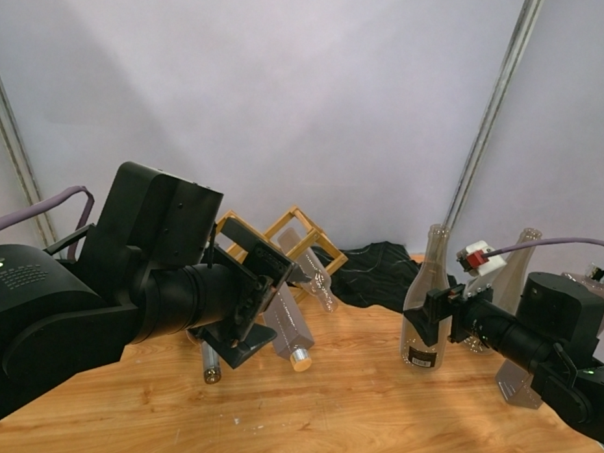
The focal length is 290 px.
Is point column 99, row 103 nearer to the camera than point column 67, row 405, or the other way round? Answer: Of point column 67, row 405 and point column 99, row 103, the lower depth value goes to point column 67, row 405.
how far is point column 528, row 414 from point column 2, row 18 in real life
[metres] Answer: The Euclidean distance from point column 2, row 18 to point column 528, row 414 measures 1.275m.
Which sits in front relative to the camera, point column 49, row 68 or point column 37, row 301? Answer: Between point column 37, row 301 and point column 49, row 68, the nearer to the camera turns out to be point column 37, row 301.
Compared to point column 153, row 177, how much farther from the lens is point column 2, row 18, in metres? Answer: The extra depth of point column 2, row 18 over point column 153, row 177 is 0.398m.
